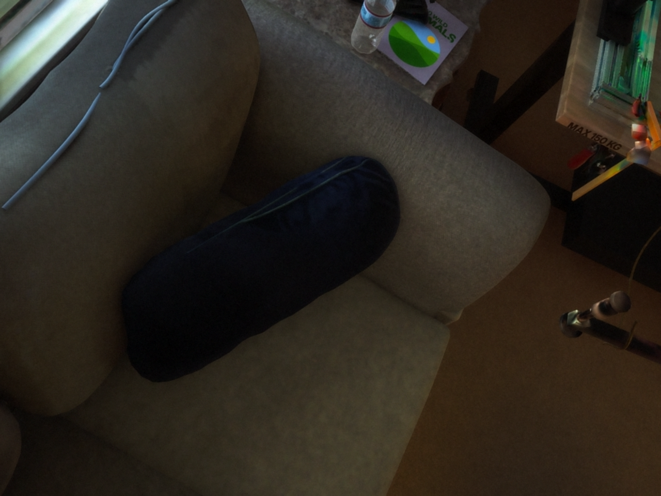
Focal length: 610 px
Need depth of the navy bolster near (355,203) from the camera. Give it in meters. Answer in JSON. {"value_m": 1.0}
Depth reading at the spot at (360,165), in meters? Answer in JSON. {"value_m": 1.1}
Which object, the spot at (554,167) or the clear plastic water bottle near (373,13), has more distance to the camera? Answer in JSON. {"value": "spot at (554,167)"}
What's the z-distance of the spot at (524,79) from the camera, in meters? Answer in JSON. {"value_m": 1.6}
How distant is the navy bolster near (355,203) from the clear plastic water bottle near (373,13), in meters? Answer in JSON. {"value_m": 0.4}
Depth to the spot at (418,344), please. Give it in meters. Answer in JSON. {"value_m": 1.3}
